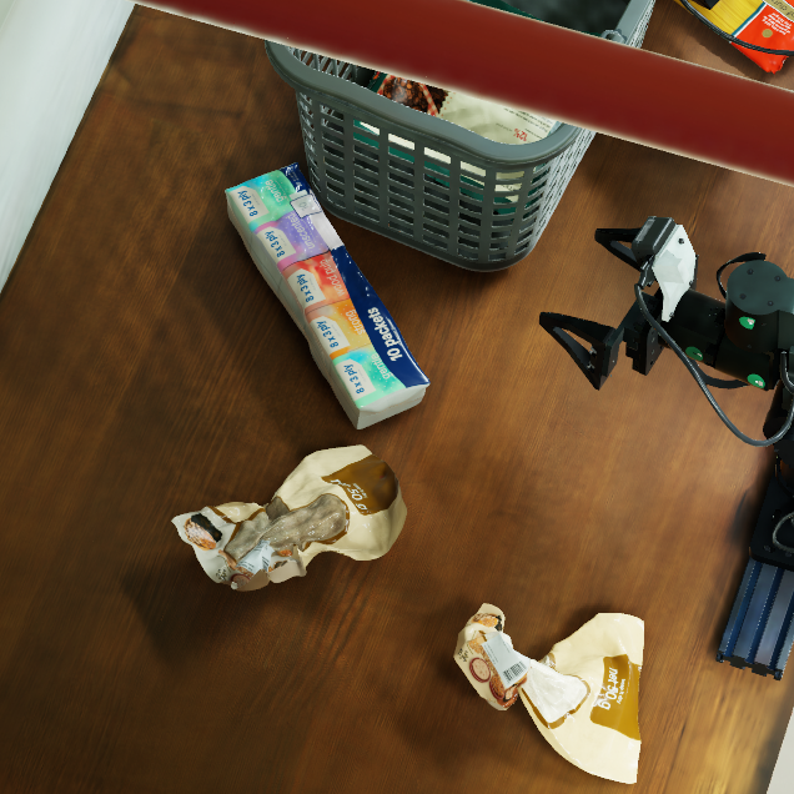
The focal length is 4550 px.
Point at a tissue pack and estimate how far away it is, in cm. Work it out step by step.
Location: (297, 241)
Edges: (255, 178), (398, 413)
Apparent size = √((398 - 255)² + (413 - 178)²) = 275 px
Real size ≈ 26.0 cm
Distance from the camera = focal length · real size / apparent size = 4550 · 26.0 / 275 = 430.2 cm
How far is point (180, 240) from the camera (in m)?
4.262
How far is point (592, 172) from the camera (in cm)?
433.9
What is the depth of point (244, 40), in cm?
440.0
